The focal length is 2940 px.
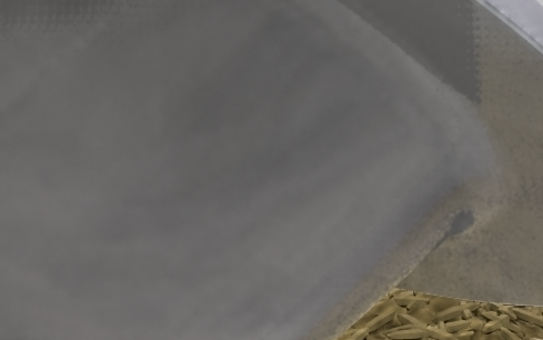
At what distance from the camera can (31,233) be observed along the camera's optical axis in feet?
0.707

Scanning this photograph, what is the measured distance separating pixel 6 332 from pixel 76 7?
0.028 metres

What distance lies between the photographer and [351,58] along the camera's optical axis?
22.1 centimetres

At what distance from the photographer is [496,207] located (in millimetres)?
257

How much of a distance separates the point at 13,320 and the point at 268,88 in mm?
26

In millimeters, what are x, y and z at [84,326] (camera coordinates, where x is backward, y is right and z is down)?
(-223, -14, 12)

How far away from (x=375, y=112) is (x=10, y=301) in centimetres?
3.2

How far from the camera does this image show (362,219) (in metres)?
0.235

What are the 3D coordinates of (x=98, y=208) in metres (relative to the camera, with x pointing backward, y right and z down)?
(-0.216, -0.013, 0.003)

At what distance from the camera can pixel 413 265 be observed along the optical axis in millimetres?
256

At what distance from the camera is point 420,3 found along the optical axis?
208 millimetres

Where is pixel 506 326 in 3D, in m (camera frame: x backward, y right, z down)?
(-0.402, 0.032, 0.021)

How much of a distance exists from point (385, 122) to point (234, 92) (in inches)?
0.64

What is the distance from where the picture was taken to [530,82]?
216mm

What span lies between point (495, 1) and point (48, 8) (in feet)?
0.104

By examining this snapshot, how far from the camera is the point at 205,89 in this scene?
21.5 centimetres

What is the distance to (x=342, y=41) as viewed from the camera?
8.64 inches
